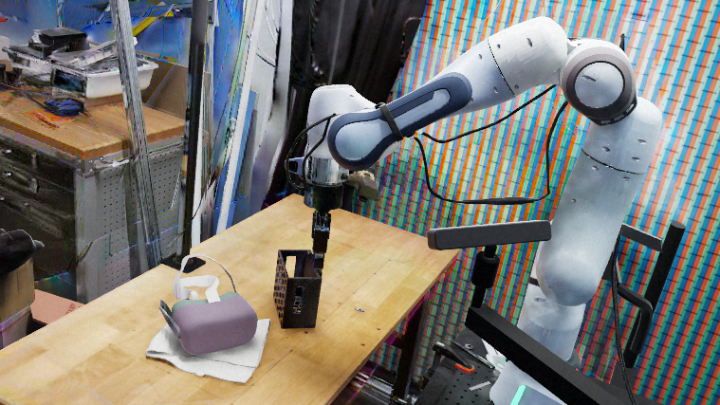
what is distance of the black basket located at (301, 292) to the camera
Measure in metres. Answer: 1.62
Is distance camera to the point at (430, 103) smaller than 1.6 m? Answer: Yes
Distance, the black basket located at (301, 292) to the headset located at (211, 317) (metres)? Answer: 0.33
Could you check which is nearer to the camera, the point at (277, 365) or the point at (378, 124)? Answer: point at (378, 124)
Not the pixel distance, the real one: how far is the white cloth located at (243, 356) from the point at (277, 365) (metres)? Answer: 0.07
Estimate depth: the white cloth located at (243, 356). Measure in metres. Answer: 1.37
How far back from the lens is the headset located at (211, 317) (metres)? Answer: 1.33
is the point at (128, 170) closer than 0.9 m to the camera Answer: No
